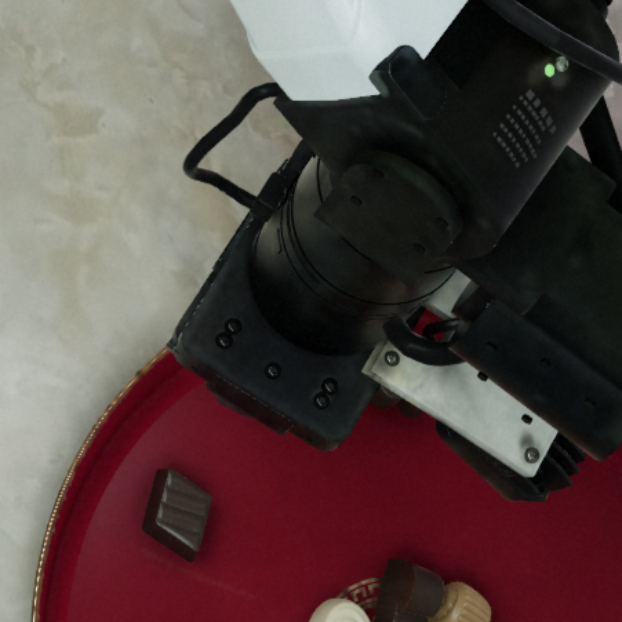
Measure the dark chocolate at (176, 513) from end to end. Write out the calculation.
Real size ~ 2.8 cm
Edge pixels: (168, 547), (186, 478)
Apparent size = sqrt((186 - 168)**2 + (547 - 478)**2) = 71 px
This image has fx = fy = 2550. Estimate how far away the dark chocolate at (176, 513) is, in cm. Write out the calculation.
Distance = focal length * real size / apparent size = 2550 * 2.8 / 71 = 100.6 cm
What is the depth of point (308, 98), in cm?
69.6
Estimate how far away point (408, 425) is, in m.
1.029
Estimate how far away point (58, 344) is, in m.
1.002
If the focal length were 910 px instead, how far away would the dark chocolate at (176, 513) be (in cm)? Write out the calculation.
Distance = focal length * real size / apparent size = 910 * 2.8 / 71 = 35.9 cm
